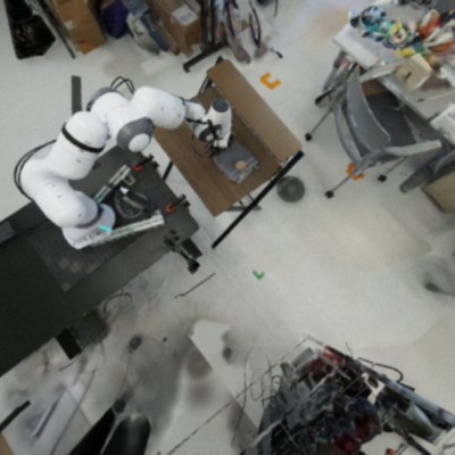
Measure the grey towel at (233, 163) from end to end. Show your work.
True size ~ 17.6 cm
Endpoints: (223, 172), (249, 152)
Size in the image = sqrt((249 - 223)**2 + (172 - 152)**2) = 33 px
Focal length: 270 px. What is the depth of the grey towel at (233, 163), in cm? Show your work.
Distance = focal length * true size / size in the image = 270 * 17.6 / 33 = 144.0 cm
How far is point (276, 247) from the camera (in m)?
2.065
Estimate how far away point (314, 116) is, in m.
2.328
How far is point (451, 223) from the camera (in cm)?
217.2
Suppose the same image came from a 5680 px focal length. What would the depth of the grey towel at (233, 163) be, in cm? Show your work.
Distance = focal length * true size / size in the image = 5680 * 17.6 / 33 = 3029.3 cm
